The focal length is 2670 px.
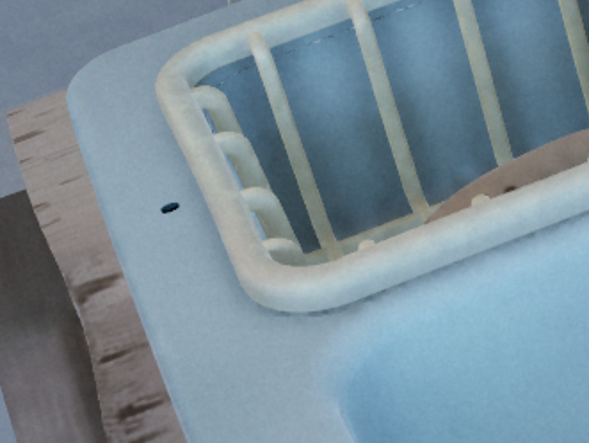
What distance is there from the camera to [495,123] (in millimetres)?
659

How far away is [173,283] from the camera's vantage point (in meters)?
0.568

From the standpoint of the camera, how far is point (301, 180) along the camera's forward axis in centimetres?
65.5

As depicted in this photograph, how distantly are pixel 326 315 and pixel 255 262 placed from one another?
2.1 cm

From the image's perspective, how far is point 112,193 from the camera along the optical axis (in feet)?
2.003

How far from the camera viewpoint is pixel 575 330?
54.5 cm

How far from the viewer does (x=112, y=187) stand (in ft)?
2.010

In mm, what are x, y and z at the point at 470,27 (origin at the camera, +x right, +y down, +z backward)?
(43, -47, -648)

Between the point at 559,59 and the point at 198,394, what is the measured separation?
0.180 meters

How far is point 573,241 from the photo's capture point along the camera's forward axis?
1.773 ft

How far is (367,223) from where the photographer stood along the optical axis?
26.39 inches

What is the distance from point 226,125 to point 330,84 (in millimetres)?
37

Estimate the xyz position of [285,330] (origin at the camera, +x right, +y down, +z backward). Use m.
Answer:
(-0.002, 0.022, -0.540)

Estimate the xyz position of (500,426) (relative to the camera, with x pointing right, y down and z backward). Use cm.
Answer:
(4.3, 4.2, -54.9)

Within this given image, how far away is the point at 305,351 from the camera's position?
0.531m

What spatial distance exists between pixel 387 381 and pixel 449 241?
31 mm

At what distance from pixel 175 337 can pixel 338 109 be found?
5.03 inches
